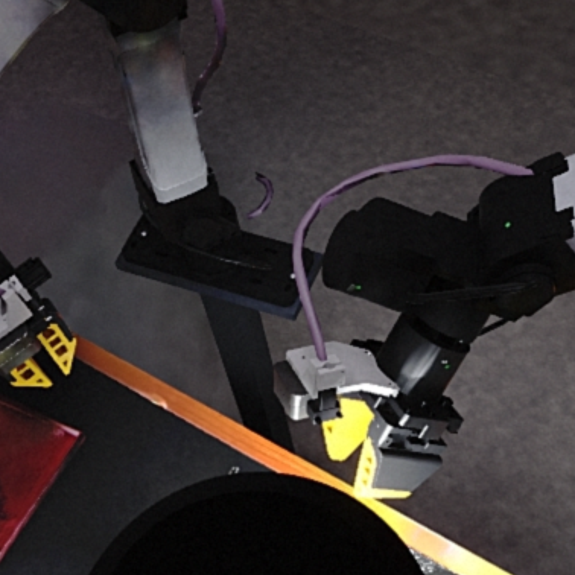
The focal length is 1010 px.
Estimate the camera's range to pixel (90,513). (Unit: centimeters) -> 92.8
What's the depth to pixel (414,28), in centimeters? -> 240.7
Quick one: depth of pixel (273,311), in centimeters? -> 103.2
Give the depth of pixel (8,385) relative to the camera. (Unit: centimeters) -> 101.9
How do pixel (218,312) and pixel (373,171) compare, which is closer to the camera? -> pixel (373,171)
